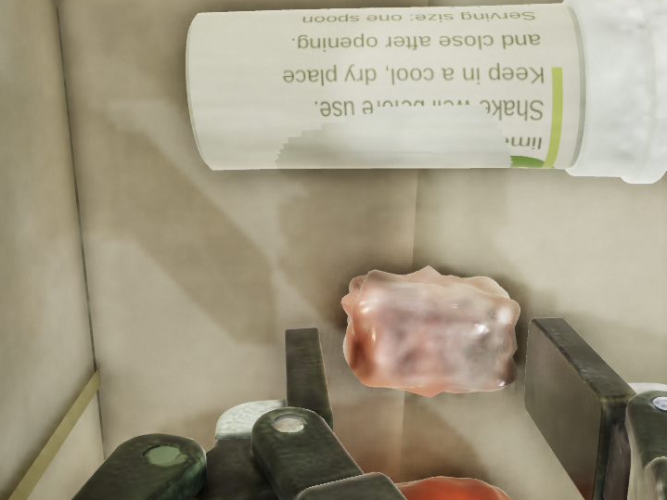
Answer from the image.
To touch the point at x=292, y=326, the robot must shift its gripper 0.027 m to the left, 0.004 m up and 0.011 m forward.
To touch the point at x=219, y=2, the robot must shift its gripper 0.041 m to the left, 0.074 m up and 0.013 m forward.
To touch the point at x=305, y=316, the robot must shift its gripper 0.024 m to the left, 0.007 m up and 0.010 m forward.
